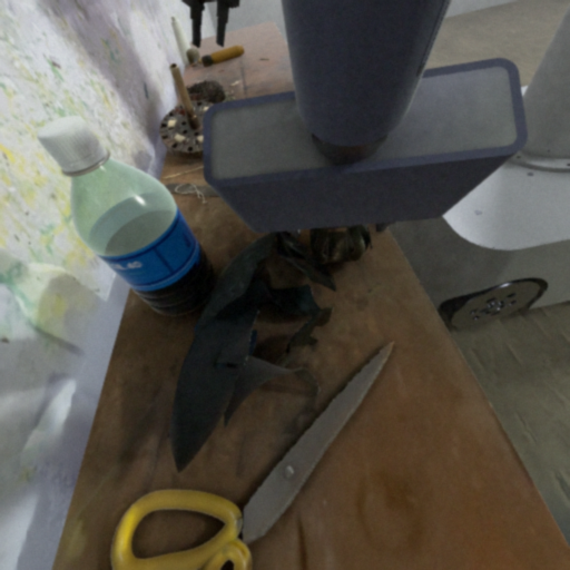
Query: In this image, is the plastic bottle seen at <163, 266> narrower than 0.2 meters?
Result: Yes.
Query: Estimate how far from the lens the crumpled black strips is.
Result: 0.192 meters.
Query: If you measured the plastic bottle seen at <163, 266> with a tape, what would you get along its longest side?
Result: 0.151 meters.
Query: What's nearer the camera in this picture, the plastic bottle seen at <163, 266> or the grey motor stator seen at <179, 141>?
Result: The plastic bottle.
